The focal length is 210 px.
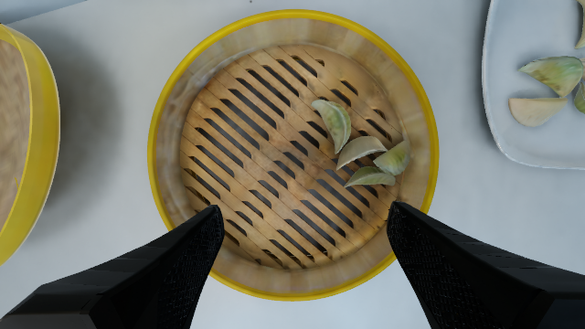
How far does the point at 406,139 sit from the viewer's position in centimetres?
22.4

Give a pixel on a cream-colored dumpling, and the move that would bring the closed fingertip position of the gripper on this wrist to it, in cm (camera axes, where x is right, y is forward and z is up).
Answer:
(521, 112), offset (25.6, 12.3, 8.9)

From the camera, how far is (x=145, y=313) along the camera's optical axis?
0.061 meters

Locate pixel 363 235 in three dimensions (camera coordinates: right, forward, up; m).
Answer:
(0.078, 0.232, -0.078)

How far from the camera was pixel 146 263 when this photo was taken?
6.5cm

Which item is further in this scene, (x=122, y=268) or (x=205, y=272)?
(x=205, y=272)

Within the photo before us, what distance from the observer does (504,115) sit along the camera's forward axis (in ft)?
0.818

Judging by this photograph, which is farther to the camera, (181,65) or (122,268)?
(181,65)

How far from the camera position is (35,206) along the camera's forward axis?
6.92 inches

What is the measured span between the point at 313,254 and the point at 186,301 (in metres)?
0.169

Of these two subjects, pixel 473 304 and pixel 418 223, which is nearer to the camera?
pixel 473 304

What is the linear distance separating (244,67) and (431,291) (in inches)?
9.31

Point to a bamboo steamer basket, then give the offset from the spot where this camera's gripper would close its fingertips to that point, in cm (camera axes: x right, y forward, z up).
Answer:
(406, 117), offset (10.9, 9.6, 7.7)

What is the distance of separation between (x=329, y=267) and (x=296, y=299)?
0.179ft

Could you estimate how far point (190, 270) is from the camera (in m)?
0.087

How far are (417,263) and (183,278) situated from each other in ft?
0.319

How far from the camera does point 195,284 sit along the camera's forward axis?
3.56 inches

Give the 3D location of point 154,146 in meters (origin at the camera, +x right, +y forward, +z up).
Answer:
(-0.121, 0.186, 0.016)

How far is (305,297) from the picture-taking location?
0.607ft

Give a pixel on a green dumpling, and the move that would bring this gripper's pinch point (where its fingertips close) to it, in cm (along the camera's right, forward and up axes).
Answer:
[339,117], offset (3.8, 8.2, 7.4)
